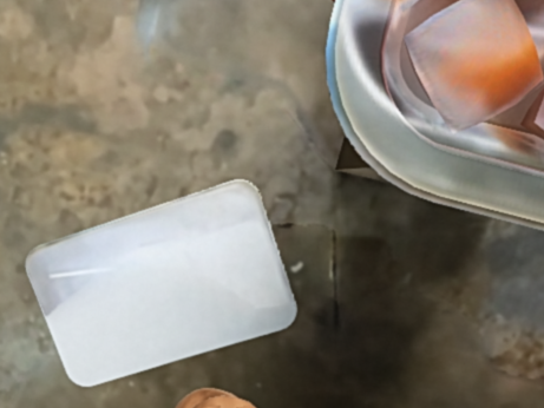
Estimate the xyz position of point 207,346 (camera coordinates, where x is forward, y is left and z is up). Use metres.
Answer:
(0.269, 0.054, -0.114)

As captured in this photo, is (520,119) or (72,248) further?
(72,248)

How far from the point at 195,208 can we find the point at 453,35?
0.673 feet

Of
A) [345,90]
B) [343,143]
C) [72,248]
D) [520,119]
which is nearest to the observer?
[345,90]

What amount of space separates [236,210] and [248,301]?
0.07m

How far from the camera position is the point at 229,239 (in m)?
0.26

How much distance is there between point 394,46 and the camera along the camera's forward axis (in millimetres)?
99

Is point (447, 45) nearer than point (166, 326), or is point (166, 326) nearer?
point (447, 45)

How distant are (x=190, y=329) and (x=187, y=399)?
206mm

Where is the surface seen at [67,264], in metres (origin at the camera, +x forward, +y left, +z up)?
(0.251, 0.163, -0.048)

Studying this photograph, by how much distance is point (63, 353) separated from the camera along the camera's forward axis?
10.08 inches

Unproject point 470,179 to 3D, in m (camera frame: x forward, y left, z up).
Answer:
(0.084, -0.042, 0.005)

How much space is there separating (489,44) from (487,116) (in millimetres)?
17

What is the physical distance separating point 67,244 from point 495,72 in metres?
0.27

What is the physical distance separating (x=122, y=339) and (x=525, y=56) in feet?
0.94

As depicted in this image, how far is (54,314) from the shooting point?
0.830 ft

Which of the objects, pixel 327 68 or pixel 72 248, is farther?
pixel 72 248

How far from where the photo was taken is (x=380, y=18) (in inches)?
3.11

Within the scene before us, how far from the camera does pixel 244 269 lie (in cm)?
26.7

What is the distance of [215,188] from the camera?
0.26m

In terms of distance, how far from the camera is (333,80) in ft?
0.26

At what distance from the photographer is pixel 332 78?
7.9 cm

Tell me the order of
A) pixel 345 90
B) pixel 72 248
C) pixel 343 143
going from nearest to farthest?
pixel 345 90 → pixel 72 248 → pixel 343 143
